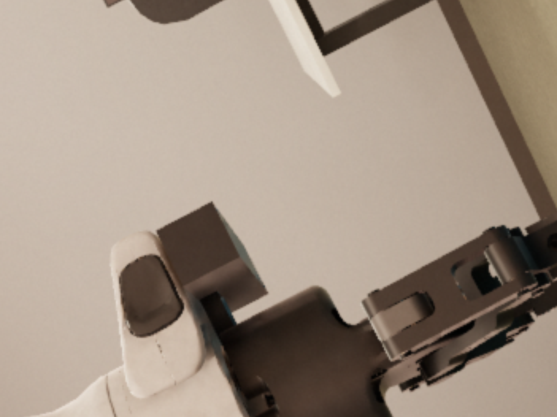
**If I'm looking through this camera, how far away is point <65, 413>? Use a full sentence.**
The distance from the camera to point <65, 413> is 57.5 centimeters.

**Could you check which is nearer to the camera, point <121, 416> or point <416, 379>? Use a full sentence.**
Of the two, point <121, 416> and point <416, 379>, the one nearest the camera is point <121, 416>.

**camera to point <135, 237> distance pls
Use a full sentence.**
The estimated depth of point <135, 237> from the camera is 57.8 centimeters.

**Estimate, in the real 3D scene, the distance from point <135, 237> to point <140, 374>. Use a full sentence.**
From point <135, 237> to point <140, 374> it is 5.7 centimeters.

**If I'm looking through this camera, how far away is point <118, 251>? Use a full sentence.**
Point <118, 251> sits 57.7 centimeters from the camera.

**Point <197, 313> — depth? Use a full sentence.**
In camera coordinates, point <197, 313> has a depth of 59.5 centimeters.

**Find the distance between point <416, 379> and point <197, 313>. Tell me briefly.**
Straight-line distance, point <416, 379> to point <197, 313>: 10.9 centimeters.

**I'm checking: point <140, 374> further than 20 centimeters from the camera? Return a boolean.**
true

